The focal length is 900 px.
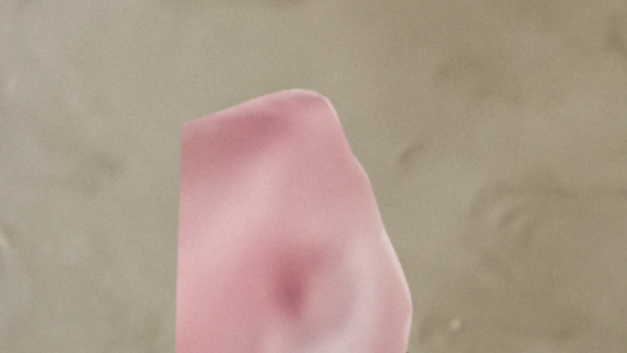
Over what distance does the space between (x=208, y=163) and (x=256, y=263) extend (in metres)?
0.011

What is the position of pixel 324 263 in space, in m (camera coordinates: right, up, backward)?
(0.001, -0.008, -0.084)

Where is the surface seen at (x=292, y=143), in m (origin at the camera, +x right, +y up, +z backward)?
(-0.002, 0.003, -0.086)

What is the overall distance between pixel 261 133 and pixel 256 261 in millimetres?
14

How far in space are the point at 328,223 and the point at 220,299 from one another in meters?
0.013

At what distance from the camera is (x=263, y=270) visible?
0.080 metres

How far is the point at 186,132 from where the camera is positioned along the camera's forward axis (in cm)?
9.0

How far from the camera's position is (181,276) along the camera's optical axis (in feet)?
0.255

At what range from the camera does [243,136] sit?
0.088m

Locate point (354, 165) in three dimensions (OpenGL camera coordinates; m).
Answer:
(0.004, 0.001, -0.090)

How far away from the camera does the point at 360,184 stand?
0.295ft

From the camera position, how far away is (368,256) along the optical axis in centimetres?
9.0

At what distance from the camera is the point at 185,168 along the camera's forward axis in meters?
0.085

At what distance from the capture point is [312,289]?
0.272ft

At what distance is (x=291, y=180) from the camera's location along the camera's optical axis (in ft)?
0.276
